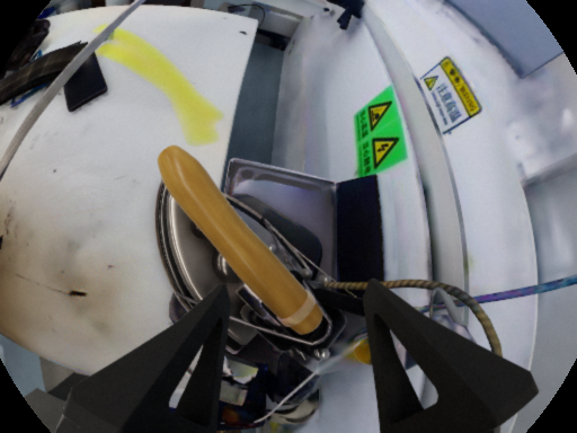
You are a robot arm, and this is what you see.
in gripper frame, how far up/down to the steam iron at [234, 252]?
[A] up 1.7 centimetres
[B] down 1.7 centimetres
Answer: [B]
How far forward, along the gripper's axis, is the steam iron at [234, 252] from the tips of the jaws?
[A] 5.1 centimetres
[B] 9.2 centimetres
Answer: [A]
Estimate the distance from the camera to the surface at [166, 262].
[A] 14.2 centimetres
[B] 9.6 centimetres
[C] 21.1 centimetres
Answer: [C]
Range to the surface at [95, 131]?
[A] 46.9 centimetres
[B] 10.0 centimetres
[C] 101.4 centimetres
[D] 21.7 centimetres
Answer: [D]
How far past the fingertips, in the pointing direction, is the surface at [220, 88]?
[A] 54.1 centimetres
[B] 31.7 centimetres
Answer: [B]
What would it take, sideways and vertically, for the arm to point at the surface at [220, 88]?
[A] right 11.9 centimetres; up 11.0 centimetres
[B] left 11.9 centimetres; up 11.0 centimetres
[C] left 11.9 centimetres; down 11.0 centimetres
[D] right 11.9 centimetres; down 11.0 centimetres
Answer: [B]
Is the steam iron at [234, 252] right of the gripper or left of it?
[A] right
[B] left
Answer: [B]
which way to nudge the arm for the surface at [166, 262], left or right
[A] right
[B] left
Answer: [B]
